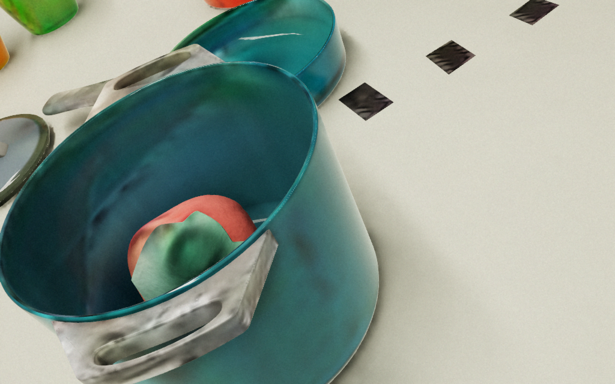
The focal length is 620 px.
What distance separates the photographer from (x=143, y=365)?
14.2cm

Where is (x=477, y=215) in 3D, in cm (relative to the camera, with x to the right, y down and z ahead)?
(6.7, 0.9, 24.5)

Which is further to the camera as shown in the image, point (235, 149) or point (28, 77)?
point (28, 77)

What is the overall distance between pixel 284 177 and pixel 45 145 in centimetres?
20.9

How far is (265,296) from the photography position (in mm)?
172

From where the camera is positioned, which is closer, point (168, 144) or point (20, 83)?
point (168, 144)

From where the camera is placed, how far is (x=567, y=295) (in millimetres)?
208

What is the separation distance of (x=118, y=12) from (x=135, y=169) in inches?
12.99

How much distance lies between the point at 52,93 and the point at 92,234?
0.261 meters

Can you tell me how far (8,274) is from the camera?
0.191 meters

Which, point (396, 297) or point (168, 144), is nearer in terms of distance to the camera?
point (396, 297)

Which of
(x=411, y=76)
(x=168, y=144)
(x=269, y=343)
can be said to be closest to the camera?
(x=269, y=343)

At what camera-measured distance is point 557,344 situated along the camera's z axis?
0.648 feet

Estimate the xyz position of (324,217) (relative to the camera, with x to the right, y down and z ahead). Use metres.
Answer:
(0.005, 0.008, 0.183)

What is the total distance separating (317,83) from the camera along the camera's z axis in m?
0.324

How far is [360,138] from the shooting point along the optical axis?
30.3cm

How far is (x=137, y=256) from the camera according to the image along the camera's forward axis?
0.223 metres

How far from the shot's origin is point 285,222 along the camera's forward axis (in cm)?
16.7

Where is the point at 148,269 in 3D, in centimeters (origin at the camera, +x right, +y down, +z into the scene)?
(-5.6, 2.7, 21.9)

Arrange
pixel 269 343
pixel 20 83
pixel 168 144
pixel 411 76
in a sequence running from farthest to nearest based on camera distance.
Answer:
pixel 20 83 → pixel 411 76 → pixel 168 144 → pixel 269 343

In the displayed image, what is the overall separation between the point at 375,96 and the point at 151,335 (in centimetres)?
20.5

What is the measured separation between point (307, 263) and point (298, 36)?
0.240m

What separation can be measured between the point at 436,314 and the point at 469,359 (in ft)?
0.069
